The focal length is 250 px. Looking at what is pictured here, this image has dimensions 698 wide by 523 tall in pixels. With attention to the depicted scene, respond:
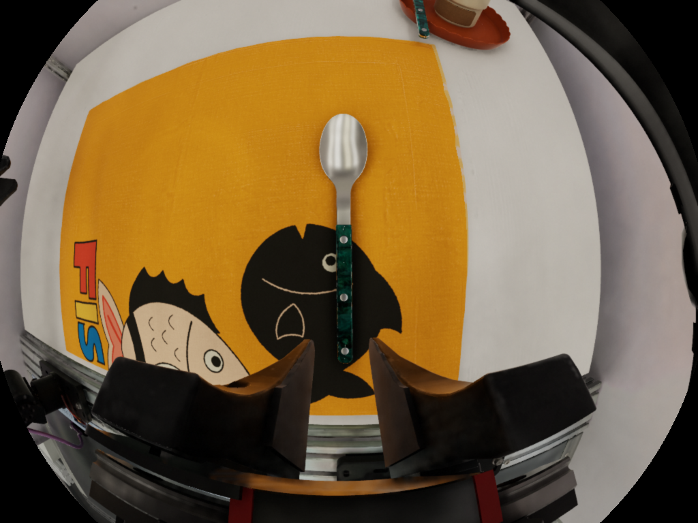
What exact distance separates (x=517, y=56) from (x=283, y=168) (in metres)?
0.39

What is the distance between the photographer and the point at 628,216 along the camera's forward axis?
192mm

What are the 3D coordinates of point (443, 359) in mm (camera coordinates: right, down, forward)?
(87, 91, 208)

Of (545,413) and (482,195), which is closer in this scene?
(545,413)

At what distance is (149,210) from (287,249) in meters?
0.17

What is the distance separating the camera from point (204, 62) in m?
0.21

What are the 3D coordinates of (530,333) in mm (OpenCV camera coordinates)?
(196, 78, 213)

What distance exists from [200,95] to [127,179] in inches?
5.28

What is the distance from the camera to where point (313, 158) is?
0.21 meters

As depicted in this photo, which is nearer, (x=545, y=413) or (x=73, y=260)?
(x=545, y=413)

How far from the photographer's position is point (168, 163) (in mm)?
209

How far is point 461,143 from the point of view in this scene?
0.22 meters

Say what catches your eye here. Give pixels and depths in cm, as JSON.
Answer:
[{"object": "spoon", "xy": [343, 131], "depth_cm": 19.8}]

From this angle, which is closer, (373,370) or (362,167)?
(373,370)

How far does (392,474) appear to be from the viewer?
0.262 ft

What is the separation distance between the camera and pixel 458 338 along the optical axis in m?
0.21

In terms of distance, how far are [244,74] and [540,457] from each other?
2.107ft

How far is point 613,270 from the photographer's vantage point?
22.8 centimetres
